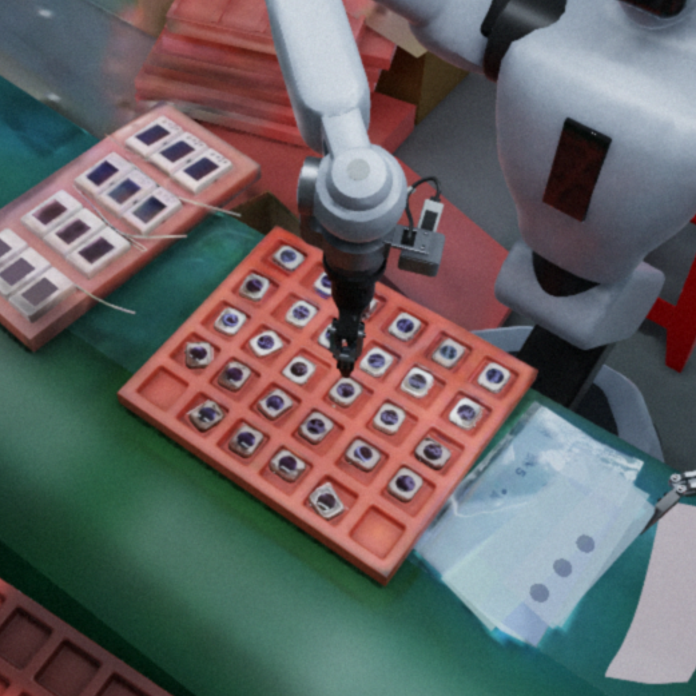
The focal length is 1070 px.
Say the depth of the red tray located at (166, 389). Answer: 1.53 m
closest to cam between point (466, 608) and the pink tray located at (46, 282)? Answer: point (466, 608)
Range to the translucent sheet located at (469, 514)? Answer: 1.45 m
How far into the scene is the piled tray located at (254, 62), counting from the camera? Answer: 2.70 m
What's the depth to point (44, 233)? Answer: 1.65 m
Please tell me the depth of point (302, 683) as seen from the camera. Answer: 1.31 m
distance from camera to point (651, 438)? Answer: 2.08 m
